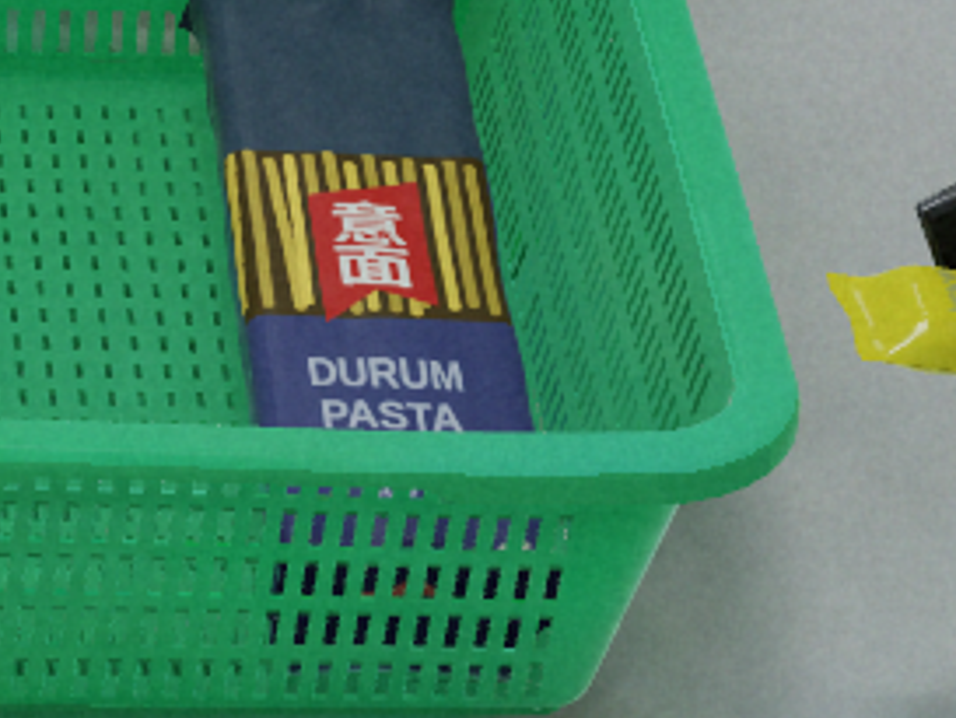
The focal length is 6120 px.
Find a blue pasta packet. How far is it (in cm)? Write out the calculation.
Location: (390, 246)
Opposite edges: (224, 230), (489, 183)
Size in pixels = sqrt((489 - 224)^2 + (230 - 183)^2) = 269 px
True size ≈ 7.3 cm
Depth = focal length * true size / size in pixels = 6120 * 7.3 / 269 = 166.1 cm
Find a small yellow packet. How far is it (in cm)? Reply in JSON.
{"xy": [901, 327], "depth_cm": 143.1}
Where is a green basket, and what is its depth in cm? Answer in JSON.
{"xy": [565, 145], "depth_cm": 158.2}
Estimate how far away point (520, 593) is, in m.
1.46
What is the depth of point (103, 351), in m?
1.58
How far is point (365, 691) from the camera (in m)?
1.46
